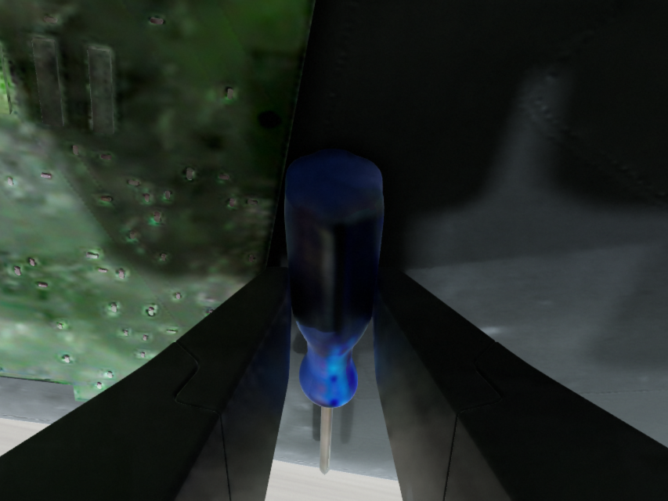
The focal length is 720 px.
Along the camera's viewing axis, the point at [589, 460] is 6.5 centimetres out.
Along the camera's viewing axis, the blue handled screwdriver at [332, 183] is 10.6 centimetres out.
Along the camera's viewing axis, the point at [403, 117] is 10.7 centimetres out.
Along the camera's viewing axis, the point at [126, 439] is 6.7 centimetres out.
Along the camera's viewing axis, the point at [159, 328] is 13.9 centimetres out.
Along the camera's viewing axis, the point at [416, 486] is 9.5 centimetres out.
